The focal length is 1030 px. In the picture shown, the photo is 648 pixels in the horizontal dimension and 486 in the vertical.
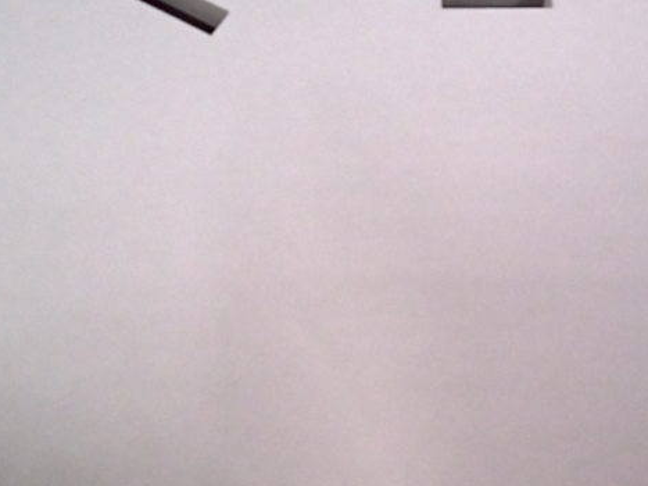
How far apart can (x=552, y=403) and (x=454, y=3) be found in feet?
0.103

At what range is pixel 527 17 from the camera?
0.072 metres

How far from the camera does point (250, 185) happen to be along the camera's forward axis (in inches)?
2.66

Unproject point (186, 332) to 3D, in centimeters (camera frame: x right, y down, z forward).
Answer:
(-0.8, 0.5, 6.4)

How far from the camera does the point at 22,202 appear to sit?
0.068 meters

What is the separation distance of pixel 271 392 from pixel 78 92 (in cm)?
2.5

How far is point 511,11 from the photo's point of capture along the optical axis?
0.238ft

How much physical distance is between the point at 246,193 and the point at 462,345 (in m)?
0.017

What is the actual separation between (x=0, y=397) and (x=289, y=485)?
1.8 cm

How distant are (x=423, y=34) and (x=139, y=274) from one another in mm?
26

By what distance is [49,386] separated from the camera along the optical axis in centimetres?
6.2

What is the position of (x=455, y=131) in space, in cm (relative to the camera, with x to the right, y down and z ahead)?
(0.9, -0.7, 6.9)

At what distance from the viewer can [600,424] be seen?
0.198 feet

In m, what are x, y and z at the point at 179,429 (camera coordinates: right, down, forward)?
(-0.008, 0.011, 0.061)

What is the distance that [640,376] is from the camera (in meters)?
0.061

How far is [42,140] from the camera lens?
0.069m

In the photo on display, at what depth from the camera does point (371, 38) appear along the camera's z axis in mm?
72
